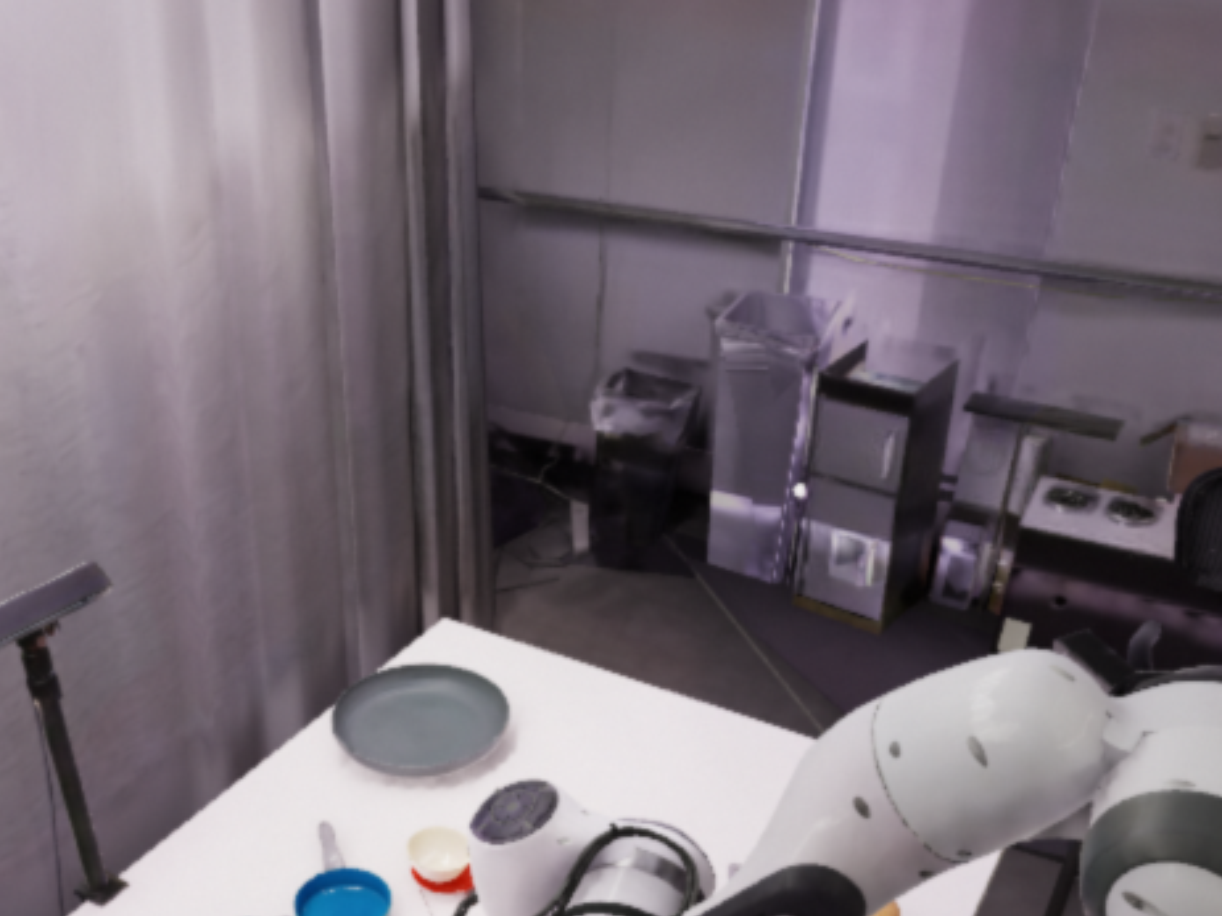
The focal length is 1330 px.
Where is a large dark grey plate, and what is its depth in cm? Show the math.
Location: (431, 703)
Edges: (330, 720), (509, 720)
Size in the image = 509 − 330 = 179 px
Physical size ≈ 25.0 cm
Distance = focal length × physical size ÷ size in the image = 1330 × 25.0 ÷ 179 = 185.8 cm
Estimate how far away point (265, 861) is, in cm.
164.7
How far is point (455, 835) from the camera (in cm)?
164.3
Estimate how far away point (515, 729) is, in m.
1.884
